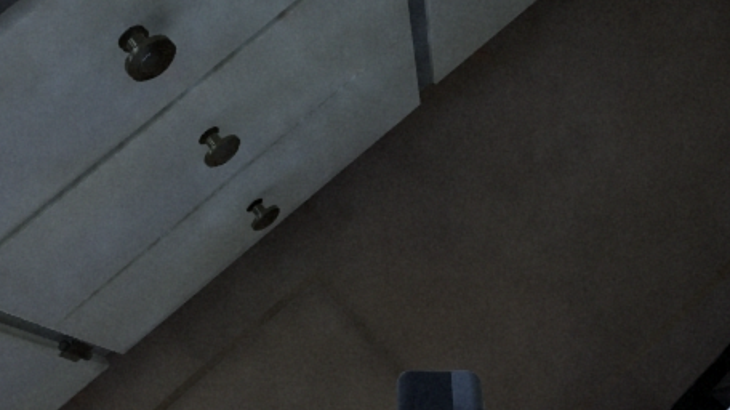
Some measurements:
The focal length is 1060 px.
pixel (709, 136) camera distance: 1.2 metres
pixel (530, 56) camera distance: 1.3 metres
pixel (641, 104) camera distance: 1.2 metres
